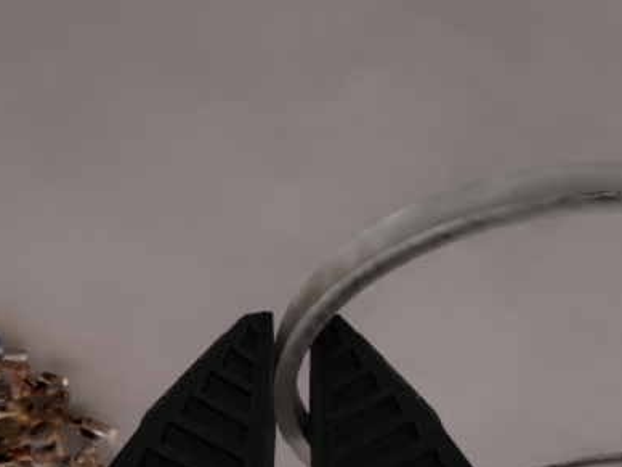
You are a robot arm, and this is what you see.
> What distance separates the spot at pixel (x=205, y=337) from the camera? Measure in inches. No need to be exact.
Around 8 inches.
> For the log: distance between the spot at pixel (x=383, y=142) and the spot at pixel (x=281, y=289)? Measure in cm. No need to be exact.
approx 5 centimetres
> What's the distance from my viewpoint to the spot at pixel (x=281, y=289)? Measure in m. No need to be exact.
Roughly 0.19 metres.
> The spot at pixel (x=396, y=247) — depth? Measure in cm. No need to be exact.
Somewhere near 10 centimetres.
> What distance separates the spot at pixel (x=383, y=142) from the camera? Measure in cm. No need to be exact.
That's 16 centimetres.
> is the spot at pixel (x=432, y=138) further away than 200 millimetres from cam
no
